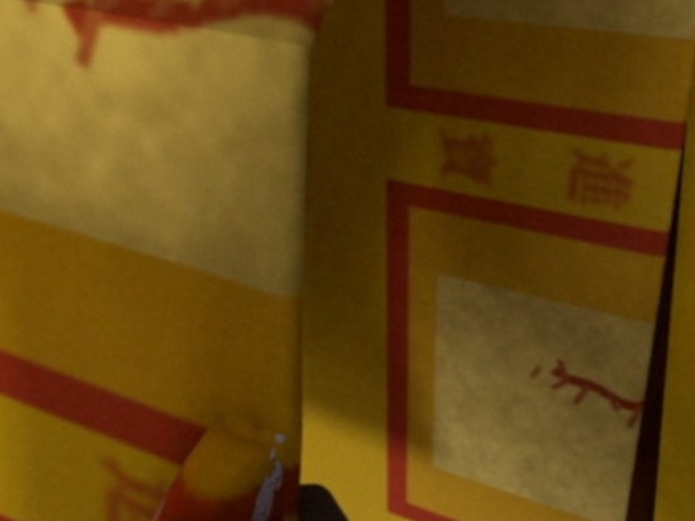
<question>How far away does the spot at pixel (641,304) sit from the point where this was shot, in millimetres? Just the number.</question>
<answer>243</answer>
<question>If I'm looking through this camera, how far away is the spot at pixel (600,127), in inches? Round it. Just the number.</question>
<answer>9</answer>
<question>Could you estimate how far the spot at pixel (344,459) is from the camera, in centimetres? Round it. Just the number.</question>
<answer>32</answer>
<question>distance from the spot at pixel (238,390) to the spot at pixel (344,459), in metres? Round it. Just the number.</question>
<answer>0.23</answer>
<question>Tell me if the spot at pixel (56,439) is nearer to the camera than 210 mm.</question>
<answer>yes</answer>
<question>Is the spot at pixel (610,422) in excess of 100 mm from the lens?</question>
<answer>yes</answer>
